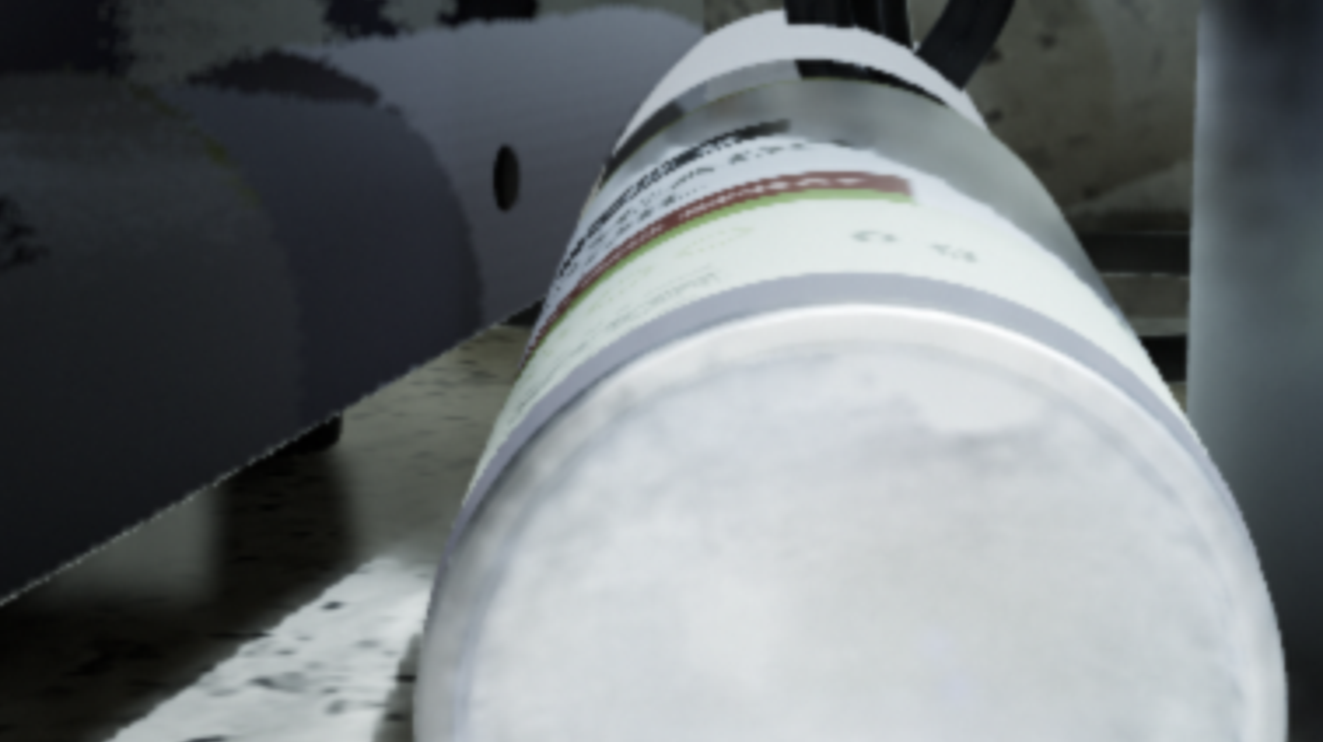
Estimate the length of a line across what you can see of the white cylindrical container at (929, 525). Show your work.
Real size: about 4.7 cm
Edge pixels: (455, 525), (1245, 525)
Apparent size = 1245 - 455 = 790 px
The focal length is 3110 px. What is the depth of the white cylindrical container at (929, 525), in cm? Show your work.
Distance from the camera = focal length * real size / apparent size = 3110 * 4.7 / 790 = 18.5 cm
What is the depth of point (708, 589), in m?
0.191
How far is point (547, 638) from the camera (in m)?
0.188
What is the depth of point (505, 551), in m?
0.184
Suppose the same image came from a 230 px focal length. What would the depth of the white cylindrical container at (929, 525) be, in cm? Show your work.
Distance from the camera = focal length * real size / apparent size = 230 * 4.7 / 790 = 1.4 cm
